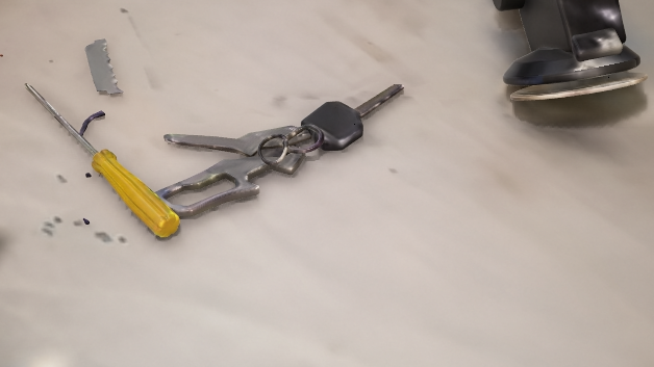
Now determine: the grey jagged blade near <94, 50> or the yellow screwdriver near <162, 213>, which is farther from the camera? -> the grey jagged blade
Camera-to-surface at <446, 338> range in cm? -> 55.9 centimeters
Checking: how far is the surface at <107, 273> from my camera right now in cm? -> 58.4 centimeters
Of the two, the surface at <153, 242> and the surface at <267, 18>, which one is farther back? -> the surface at <267, 18>
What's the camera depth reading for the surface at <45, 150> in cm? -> 63.9 centimeters
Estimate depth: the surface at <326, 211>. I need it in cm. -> 61.1 centimeters
